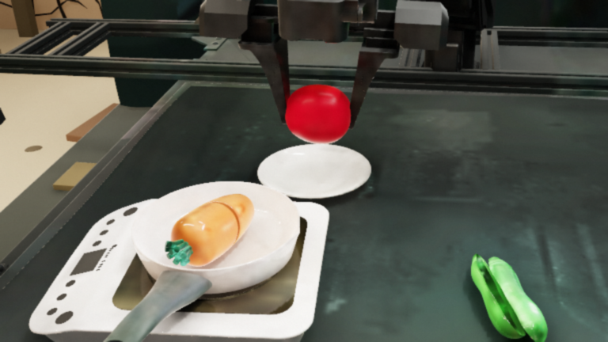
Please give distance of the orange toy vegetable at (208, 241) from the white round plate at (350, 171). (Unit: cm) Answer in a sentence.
In the real scene, the orange toy vegetable at (208, 241) and the white round plate at (350, 171) are separated by 22.2 cm, point to point.
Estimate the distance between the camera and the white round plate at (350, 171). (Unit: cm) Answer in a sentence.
The distance from the camera to the white round plate at (350, 171) is 64.3 cm.
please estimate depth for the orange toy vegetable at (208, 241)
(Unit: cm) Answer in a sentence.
From where the picture was taken, the orange toy vegetable at (208, 241) is about 44.9 cm away.
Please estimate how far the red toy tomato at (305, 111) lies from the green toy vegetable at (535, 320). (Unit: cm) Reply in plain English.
Straight-line distance, the red toy tomato at (305, 111) to the green toy vegetable at (535, 320): 23.4 cm.
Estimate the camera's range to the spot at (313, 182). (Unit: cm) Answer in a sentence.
The spot at (313, 182) is at a depth of 63.1 cm.
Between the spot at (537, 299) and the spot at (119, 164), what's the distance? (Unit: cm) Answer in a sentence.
Measured in 3D, the distance from the spot at (537, 299) to the spot at (119, 164) is 39.6 cm.
